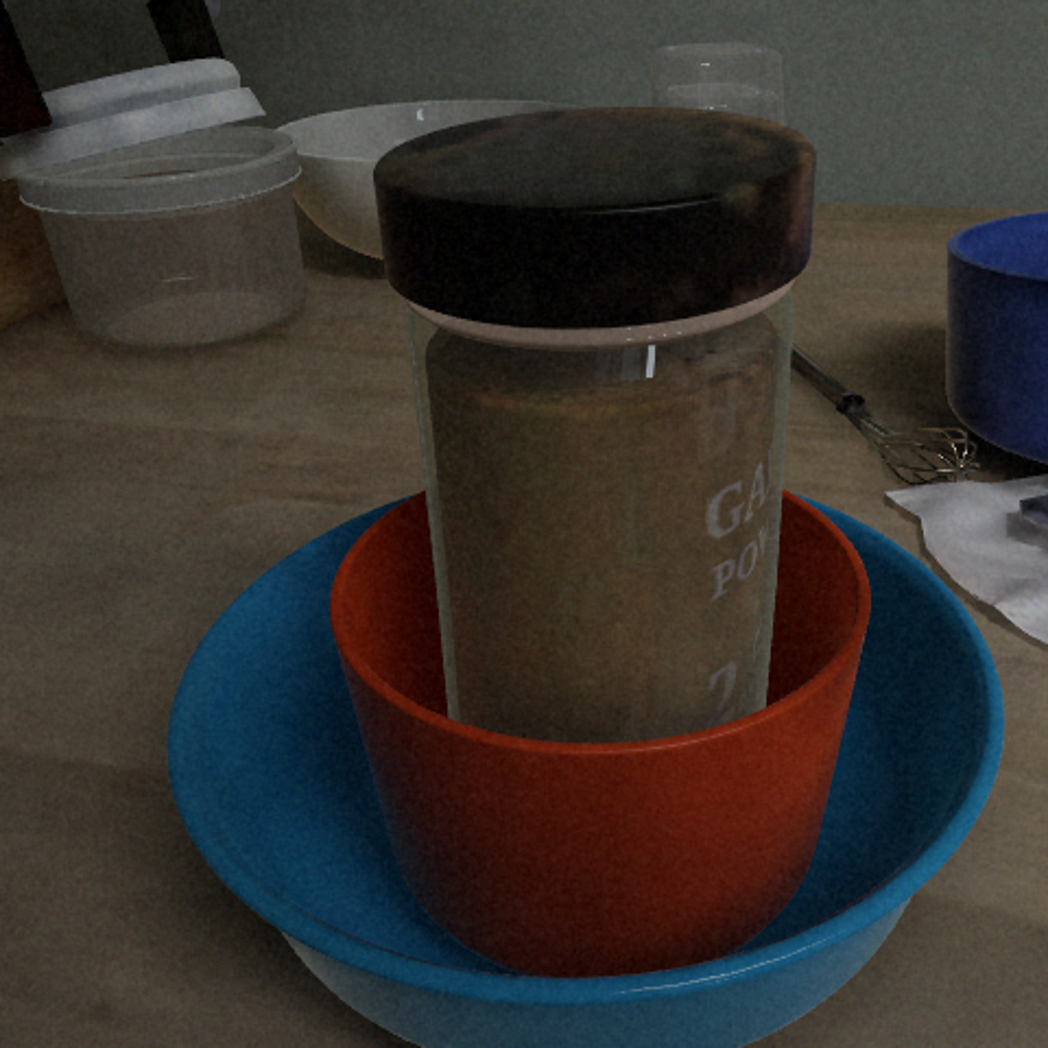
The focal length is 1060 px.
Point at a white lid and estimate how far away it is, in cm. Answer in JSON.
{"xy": [173, 110], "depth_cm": 34.2}
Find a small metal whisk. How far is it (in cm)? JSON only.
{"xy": [817, 380], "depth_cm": 33.3}
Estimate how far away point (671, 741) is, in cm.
11.6
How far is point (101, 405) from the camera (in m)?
0.338
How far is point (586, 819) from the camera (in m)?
0.121
